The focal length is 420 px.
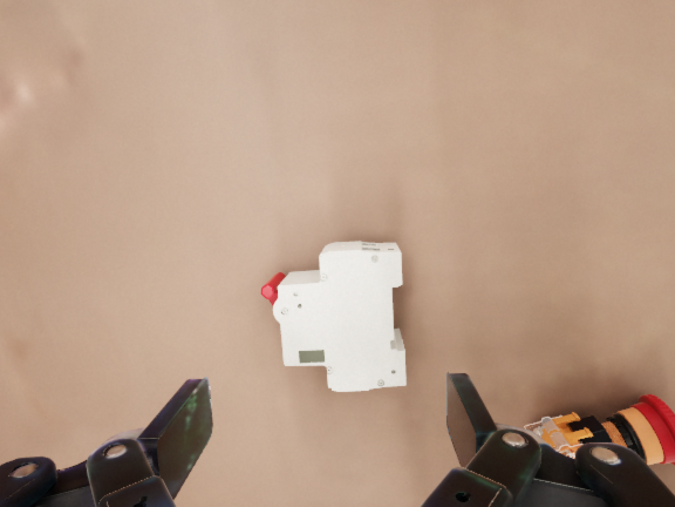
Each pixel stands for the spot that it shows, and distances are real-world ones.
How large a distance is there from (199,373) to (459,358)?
0.534 ft

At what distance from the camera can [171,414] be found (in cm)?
12.3

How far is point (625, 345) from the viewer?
246 millimetres

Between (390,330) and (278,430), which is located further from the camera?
(278,430)

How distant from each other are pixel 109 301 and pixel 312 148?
0.156 metres

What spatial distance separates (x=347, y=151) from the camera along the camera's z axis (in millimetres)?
238

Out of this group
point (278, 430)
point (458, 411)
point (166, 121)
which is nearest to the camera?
point (458, 411)

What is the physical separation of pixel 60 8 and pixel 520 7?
252 mm

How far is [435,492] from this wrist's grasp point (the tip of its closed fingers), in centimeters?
8.3

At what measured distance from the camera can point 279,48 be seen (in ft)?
0.758

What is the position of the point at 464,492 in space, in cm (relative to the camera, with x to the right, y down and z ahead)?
(2.4, 4.5, 7.8)

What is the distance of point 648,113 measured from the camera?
0.736 ft

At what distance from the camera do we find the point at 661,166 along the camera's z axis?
8.99 inches

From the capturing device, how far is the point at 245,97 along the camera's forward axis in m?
0.236

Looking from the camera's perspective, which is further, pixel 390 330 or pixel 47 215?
pixel 47 215

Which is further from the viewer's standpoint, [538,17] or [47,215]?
[47,215]

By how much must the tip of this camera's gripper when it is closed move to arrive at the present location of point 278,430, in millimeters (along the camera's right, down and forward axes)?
(-37, 61, 108)

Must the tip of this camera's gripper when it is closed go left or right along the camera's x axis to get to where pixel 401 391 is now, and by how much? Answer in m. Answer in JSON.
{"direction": "right", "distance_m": 0.041}

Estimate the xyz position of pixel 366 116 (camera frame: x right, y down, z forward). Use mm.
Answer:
(17, -77, 234)

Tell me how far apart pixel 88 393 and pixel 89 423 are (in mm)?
20

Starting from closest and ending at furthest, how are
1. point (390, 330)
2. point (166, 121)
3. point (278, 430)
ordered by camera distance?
point (390, 330)
point (166, 121)
point (278, 430)

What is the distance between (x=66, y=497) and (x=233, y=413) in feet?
0.577

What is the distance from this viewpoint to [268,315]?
0.840 ft

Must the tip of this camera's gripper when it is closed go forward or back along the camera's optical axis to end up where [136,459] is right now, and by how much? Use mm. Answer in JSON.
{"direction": "back", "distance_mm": 59}

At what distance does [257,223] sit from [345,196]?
5.4 centimetres

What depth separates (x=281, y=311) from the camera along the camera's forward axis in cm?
21.9

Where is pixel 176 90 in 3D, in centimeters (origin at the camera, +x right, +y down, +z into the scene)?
(-9.1, -9.2, 23.8)
